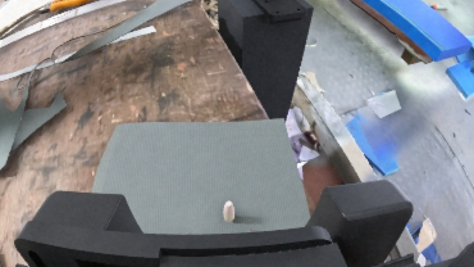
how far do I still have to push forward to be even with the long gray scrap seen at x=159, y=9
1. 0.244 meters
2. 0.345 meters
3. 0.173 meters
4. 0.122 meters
2
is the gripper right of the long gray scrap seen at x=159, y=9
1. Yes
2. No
1
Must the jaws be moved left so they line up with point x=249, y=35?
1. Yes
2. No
2
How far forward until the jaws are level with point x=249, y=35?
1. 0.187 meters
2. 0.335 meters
2
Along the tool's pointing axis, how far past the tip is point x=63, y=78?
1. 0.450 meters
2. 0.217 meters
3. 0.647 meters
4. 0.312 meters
2
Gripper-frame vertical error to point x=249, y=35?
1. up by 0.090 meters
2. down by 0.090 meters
1
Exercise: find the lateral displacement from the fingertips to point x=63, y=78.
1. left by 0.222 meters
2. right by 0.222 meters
1
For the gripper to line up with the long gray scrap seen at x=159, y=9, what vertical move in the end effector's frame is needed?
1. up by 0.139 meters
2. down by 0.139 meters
1
